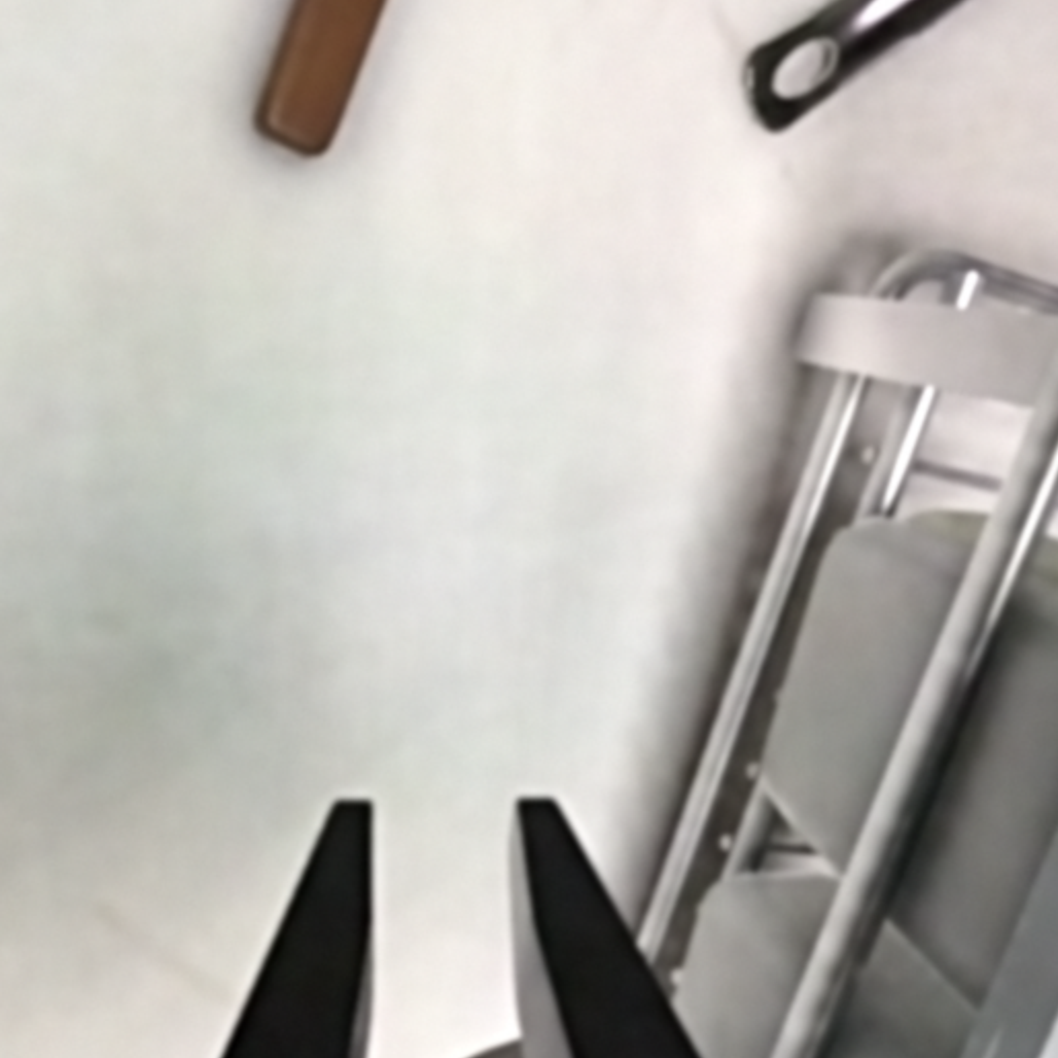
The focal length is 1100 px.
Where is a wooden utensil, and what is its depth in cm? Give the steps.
Location: (330, 40)
Endpoints: (273, 41), (359, 73)
Apparent size = sqrt((359 - 273)**2 + (73 - 41)**2) = 92 px
Real size ~ 1.5 cm
Depth = focal length * real size / apparent size = 1100 * 1.5 / 92 = 17.9 cm
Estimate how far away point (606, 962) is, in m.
0.09
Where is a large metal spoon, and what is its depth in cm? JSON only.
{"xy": [890, 23], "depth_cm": 23.4}
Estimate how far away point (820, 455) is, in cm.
23.6
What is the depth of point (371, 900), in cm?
9.8
